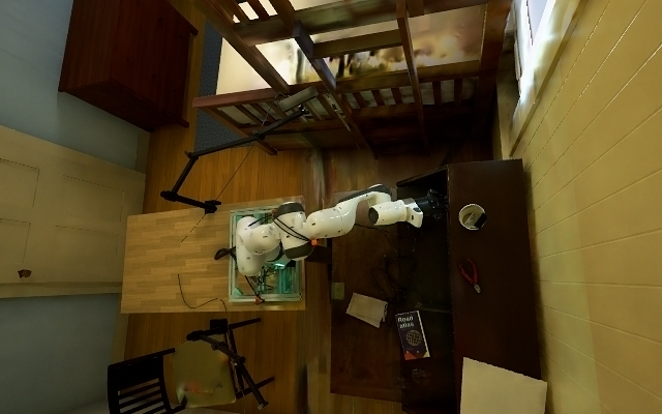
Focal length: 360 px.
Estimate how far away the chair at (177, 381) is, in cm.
216.6
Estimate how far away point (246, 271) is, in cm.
149.7
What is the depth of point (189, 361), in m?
2.296
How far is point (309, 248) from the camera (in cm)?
129.0
